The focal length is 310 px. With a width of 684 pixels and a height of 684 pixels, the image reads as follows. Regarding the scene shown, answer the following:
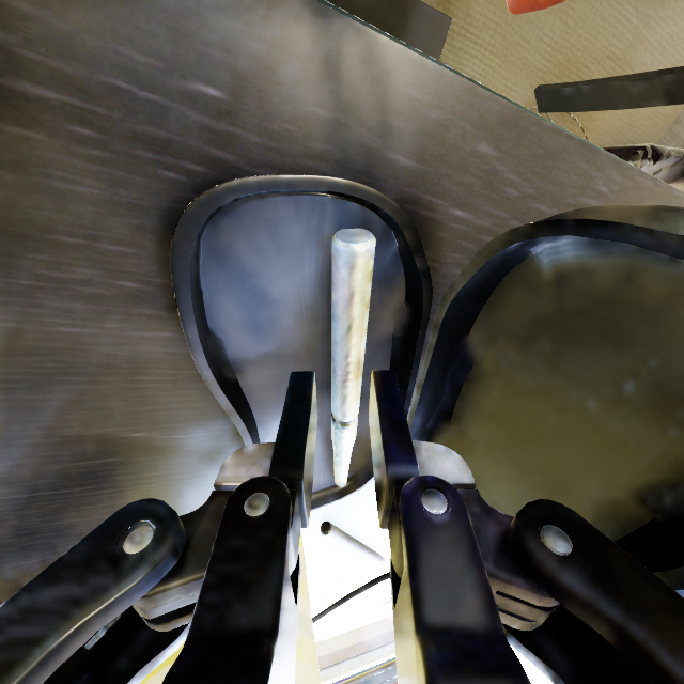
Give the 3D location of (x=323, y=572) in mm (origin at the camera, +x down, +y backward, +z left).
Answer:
(231, -307, 19)

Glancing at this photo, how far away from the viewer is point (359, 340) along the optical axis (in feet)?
0.308

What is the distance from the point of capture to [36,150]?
6.3 cm

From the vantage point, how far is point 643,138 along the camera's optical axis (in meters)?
0.931

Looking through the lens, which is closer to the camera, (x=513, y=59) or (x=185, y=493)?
(x=185, y=493)

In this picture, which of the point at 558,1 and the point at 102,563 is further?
the point at 558,1

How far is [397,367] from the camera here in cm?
12.4

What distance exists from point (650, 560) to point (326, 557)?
279mm

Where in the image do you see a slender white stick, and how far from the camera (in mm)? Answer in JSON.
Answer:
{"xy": [348, 282], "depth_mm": 79}

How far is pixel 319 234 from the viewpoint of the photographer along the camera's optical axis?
0.079 meters

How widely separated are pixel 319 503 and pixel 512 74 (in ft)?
3.295

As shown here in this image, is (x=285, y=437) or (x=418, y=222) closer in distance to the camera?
(x=285, y=437)

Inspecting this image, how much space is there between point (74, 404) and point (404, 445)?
0.364 ft

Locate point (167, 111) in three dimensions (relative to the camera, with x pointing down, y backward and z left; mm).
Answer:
(-49, -65, 37)

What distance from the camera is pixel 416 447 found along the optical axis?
7.1cm

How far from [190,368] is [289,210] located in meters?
0.068

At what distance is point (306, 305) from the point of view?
100 mm

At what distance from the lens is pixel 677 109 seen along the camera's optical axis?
90.2 centimetres
